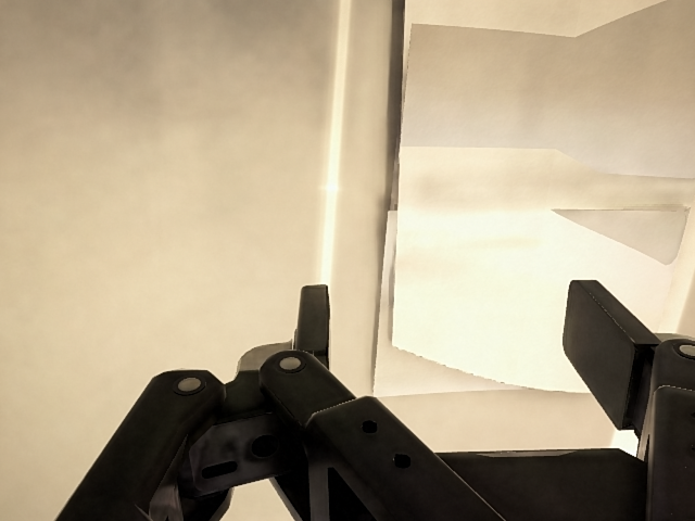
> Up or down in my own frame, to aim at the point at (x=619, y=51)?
up
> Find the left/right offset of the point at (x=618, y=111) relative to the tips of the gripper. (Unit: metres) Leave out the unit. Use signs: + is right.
+0.073
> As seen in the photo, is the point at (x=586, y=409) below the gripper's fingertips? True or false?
true
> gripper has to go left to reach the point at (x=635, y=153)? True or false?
false
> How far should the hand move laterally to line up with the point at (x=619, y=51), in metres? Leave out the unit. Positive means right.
+0.070
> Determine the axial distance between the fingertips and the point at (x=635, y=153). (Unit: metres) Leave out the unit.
0.073
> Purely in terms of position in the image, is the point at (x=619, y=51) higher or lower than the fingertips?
higher
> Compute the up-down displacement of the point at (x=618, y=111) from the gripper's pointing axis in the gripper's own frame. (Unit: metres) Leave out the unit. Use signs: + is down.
-0.040
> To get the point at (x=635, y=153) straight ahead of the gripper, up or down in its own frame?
up
